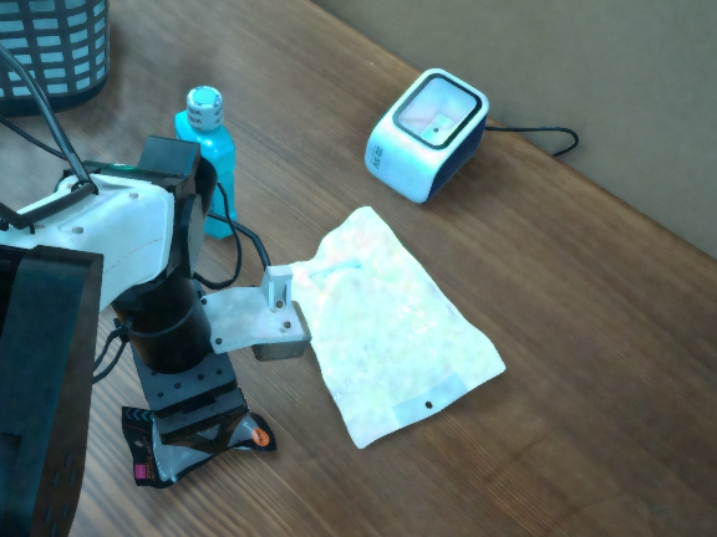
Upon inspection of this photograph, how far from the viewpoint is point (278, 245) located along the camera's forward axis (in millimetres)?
1004

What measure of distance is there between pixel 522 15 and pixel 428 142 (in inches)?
6.51

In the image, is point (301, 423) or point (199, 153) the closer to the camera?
point (199, 153)

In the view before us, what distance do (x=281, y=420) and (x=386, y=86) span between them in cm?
48.3

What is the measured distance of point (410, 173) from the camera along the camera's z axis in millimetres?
1036

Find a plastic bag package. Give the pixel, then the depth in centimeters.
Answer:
(377,333), 91.5 centimeters

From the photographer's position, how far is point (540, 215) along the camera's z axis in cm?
106.4

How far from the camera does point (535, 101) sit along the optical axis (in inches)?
43.33

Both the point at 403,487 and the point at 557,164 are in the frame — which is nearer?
the point at 403,487

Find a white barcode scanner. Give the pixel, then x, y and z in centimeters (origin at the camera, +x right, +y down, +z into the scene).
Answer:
(446, 138), at (9.4, -14.0, 105.2)

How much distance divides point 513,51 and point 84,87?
47.4 cm

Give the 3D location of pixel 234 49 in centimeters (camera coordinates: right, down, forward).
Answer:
(-15.3, -27.2, 120.1)

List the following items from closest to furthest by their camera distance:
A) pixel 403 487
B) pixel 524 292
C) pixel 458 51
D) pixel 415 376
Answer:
1. pixel 403 487
2. pixel 415 376
3. pixel 524 292
4. pixel 458 51

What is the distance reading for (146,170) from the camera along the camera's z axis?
589 mm

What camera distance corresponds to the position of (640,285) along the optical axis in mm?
1013

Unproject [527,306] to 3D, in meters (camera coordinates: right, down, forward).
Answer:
(0.169, 0.038, 0.982)

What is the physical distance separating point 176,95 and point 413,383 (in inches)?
18.61

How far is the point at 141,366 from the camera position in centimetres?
71.7

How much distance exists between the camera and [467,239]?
3.387 feet
